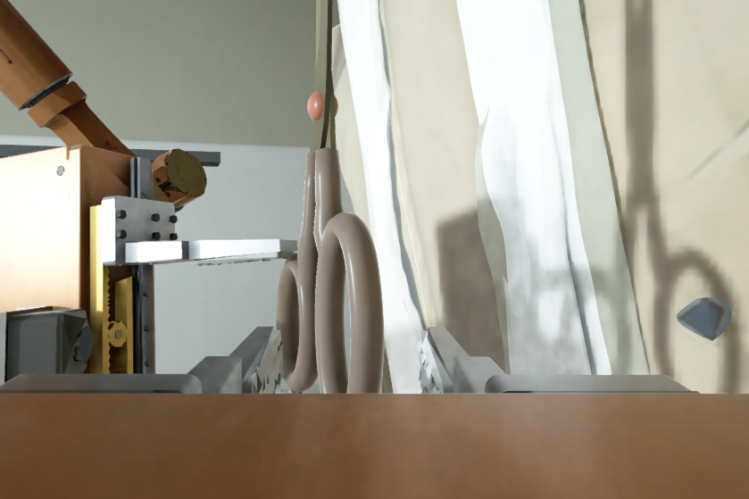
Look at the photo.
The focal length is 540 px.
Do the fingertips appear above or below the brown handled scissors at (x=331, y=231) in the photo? Below.
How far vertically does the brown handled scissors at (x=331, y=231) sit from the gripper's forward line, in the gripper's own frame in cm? 3.0cm up.
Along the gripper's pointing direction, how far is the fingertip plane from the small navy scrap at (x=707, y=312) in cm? ~7.9cm.
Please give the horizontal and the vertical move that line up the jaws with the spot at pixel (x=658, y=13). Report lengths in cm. 13.6cm right / 12.1cm up.
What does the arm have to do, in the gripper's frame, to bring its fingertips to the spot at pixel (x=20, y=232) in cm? 13.9cm left / 2.5cm up / 8.3cm forward.
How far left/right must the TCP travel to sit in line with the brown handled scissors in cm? 0.7cm left.
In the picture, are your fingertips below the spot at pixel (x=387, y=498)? No.
